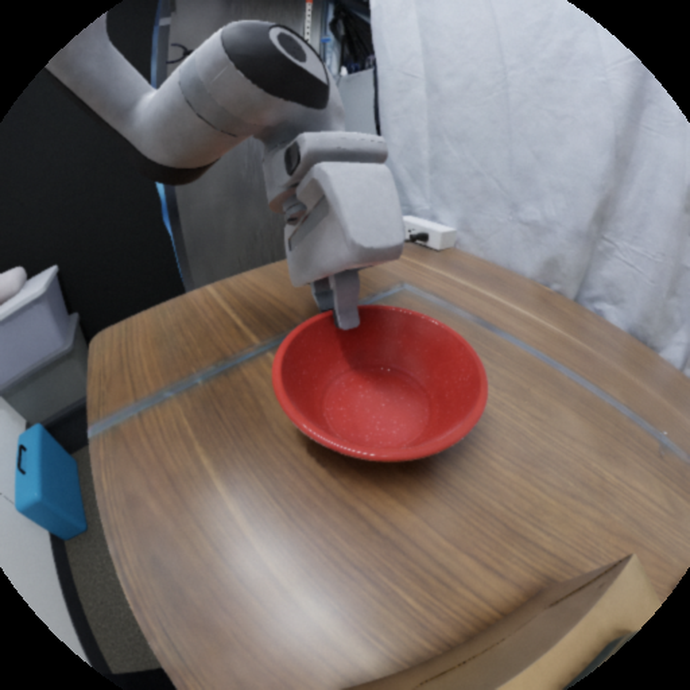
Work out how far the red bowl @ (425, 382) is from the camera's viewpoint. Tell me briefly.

The depth is 25 cm.

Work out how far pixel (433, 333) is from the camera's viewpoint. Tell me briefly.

The depth is 25 cm.

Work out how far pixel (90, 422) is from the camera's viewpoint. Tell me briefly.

The depth is 20 cm.

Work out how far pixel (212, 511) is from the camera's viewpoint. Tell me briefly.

The depth is 16 cm.

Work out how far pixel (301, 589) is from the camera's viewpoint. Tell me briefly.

The depth is 12 cm.

